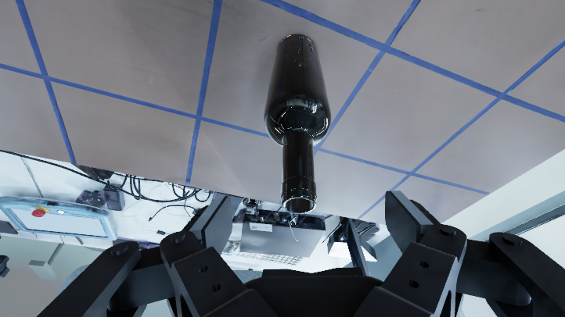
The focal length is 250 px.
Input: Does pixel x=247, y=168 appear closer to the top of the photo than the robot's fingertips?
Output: Yes.
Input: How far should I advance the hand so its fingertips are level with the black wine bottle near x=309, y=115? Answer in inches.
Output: Approx. 3.8 inches.
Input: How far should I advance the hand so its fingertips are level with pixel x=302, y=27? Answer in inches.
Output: Approx. 9.0 inches.
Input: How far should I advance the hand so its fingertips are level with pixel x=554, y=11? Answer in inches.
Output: Approx. 8.8 inches.
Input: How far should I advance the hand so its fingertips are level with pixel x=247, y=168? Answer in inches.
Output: Approx. 16.0 inches.
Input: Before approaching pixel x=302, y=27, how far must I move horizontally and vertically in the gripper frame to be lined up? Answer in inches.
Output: Move the gripper 0.1 inches left and 6.0 inches up.
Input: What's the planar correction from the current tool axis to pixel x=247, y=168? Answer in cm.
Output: In the tool frame, pointing the fingers straight at pixel x=247, y=168 calls for a shift of 12.3 centimetres left and 11.1 centimetres down.
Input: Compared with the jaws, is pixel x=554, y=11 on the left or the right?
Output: Should be right.
